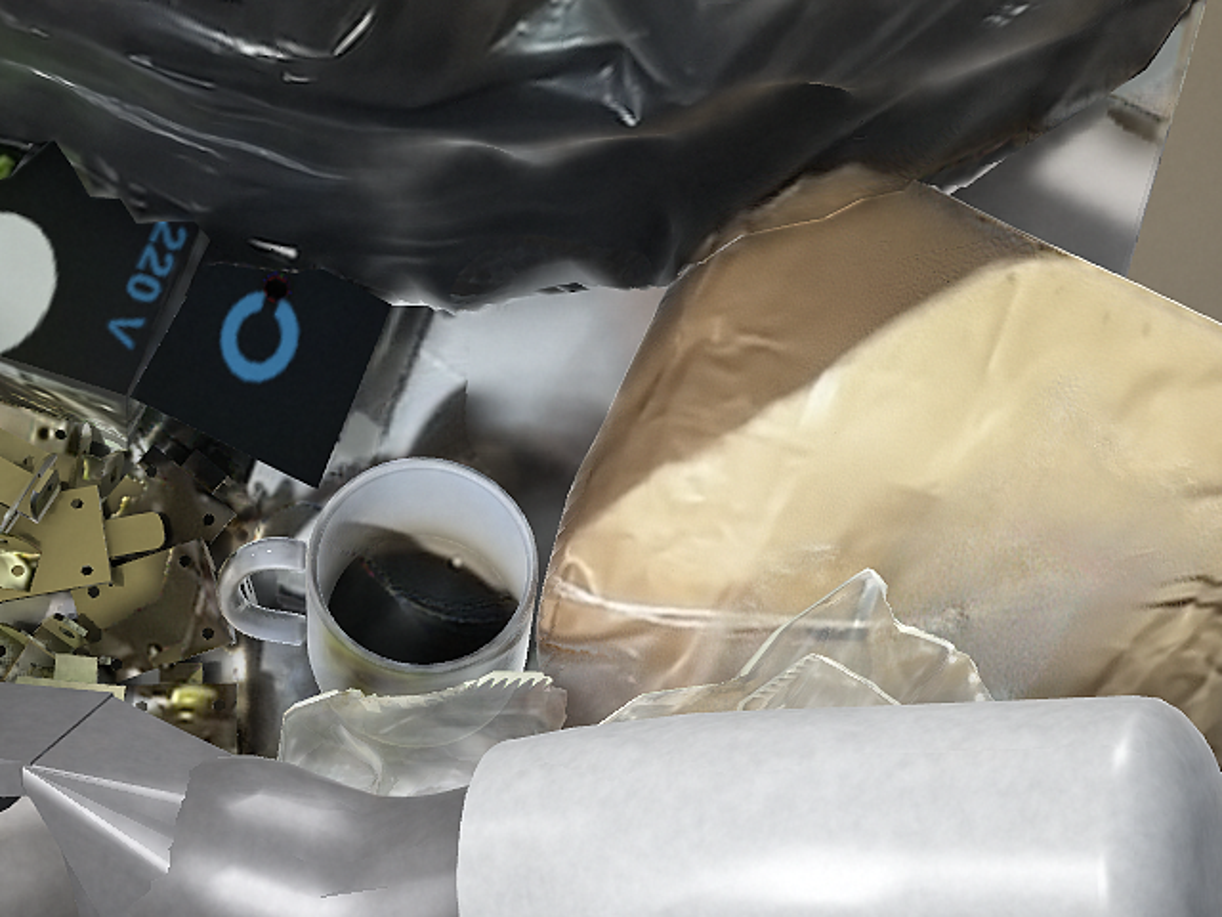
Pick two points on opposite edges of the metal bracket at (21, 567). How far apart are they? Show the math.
Actual span ≈ 1.9 cm
Opposite edges: (21, 537), (21, 591)
Span in pixels = 591 − 537 = 54 px
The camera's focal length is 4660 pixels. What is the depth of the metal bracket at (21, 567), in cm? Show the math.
Depth = focal length × actual span ÷ span in pixels = 4660 × 1.9 ÷ 54 = 164.0 cm
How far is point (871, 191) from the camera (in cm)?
165.1
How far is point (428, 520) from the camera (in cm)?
168.0
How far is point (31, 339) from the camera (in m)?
1.65
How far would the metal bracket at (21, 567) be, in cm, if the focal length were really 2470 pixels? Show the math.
Depth = focal length × actual span ÷ span in pixels = 2470 × 1.9 ÷ 54 = 86.9 cm
